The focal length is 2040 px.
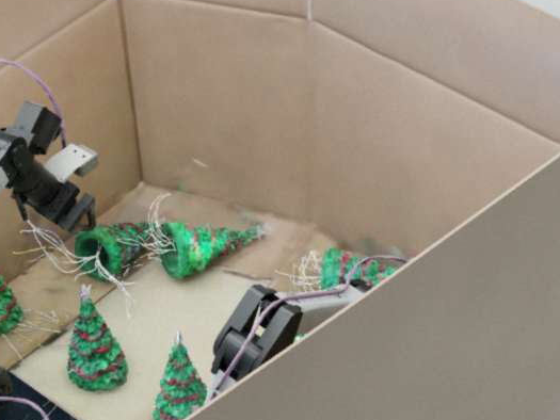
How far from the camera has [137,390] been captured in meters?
3.445

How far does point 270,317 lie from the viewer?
2.980 m

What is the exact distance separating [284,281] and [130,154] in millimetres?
404

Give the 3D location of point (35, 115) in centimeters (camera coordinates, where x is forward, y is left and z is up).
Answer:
(314.3, 37.6, 14.5)

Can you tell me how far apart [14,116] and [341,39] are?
22.70 inches

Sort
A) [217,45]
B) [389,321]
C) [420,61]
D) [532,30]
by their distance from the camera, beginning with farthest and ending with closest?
[217,45], [420,61], [532,30], [389,321]

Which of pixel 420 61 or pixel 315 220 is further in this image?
pixel 315 220

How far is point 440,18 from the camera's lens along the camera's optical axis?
325.6 centimetres

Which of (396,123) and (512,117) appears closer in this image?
(512,117)

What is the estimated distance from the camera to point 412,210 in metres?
3.517

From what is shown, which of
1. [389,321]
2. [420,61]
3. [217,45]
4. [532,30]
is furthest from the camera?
[217,45]

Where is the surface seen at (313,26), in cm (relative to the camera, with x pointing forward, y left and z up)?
(349.7, -5.7, 31.5)

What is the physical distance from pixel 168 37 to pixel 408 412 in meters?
1.051

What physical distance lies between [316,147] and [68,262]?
49.0cm

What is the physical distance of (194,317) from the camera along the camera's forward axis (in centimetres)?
357.9

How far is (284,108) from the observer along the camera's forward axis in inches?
142.63

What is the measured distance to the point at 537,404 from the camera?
3099mm

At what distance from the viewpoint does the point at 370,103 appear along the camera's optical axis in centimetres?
347.5

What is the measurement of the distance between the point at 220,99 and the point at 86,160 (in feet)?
1.595

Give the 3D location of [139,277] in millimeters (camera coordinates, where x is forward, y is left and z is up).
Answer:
(3669, 253, -122)

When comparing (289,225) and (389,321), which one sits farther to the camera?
(289,225)

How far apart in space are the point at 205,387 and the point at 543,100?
0.730 meters

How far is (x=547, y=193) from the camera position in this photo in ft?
9.280
